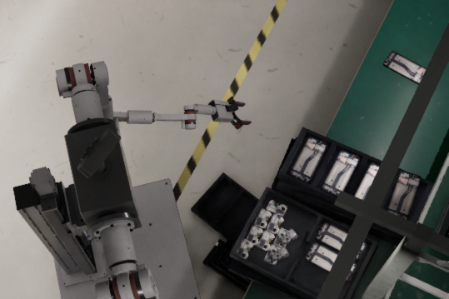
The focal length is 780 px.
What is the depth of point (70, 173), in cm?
388.5
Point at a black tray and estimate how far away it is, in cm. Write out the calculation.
Position in the image: (306, 217)
Edge pixels: (271, 278), (309, 207)
Span in pixels = sqrt((309 - 271)^2 + (278 - 207)^2) = 81 px
Real span: about 29.2 cm
Depth = focal length * real span / span in pixels = 780 * 29.2 / 81 = 281.2 cm
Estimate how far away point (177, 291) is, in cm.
321.1
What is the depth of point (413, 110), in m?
1.896
